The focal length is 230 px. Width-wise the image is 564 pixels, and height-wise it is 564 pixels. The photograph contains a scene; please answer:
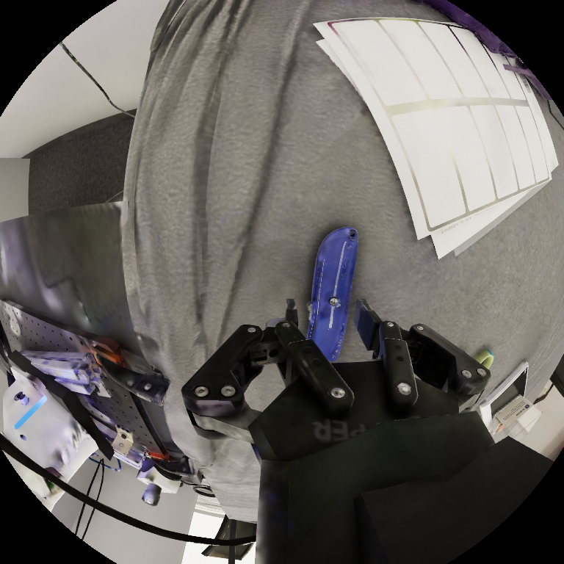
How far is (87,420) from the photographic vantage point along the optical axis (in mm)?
198

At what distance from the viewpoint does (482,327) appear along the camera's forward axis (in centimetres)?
19.4

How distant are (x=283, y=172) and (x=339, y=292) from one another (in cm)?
10.0

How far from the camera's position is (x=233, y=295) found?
182 millimetres

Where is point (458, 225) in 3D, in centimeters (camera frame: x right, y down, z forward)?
(16.0, -5.1, 15.6)

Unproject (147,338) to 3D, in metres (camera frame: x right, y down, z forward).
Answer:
(-0.134, 0.057, 0.193)

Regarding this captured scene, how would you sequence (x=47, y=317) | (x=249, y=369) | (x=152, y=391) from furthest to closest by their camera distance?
(x=47, y=317), (x=152, y=391), (x=249, y=369)

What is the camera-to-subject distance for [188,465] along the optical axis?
0.27 meters

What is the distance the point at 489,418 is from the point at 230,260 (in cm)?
54.4

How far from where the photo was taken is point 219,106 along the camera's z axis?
0.13 metres

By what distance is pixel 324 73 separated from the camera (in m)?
0.12

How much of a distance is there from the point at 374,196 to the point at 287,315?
0.12 meters

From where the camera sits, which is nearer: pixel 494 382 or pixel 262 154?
pixel 262 154

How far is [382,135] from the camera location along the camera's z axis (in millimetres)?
134

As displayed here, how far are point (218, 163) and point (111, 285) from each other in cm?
16.2

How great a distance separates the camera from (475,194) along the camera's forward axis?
0.466 feet

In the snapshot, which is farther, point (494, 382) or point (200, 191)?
point (494, 382)
